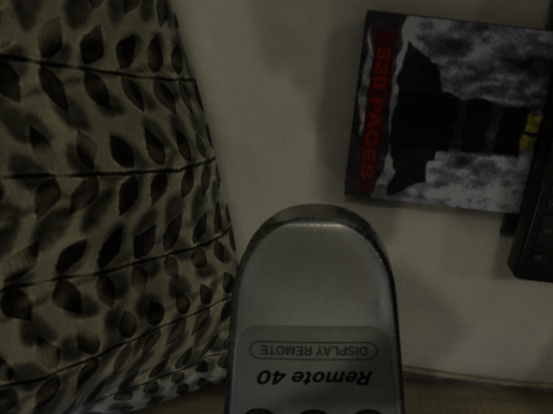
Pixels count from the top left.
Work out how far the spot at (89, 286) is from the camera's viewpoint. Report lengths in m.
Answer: 0.227 meters
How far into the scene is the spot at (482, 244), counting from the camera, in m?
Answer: 0.294 meters
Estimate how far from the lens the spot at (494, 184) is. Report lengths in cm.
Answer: 25.4 centimeters
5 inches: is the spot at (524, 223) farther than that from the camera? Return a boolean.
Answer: true
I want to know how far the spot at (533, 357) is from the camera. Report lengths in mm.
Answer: 322 millimeters
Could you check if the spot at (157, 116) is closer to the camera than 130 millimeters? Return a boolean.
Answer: false
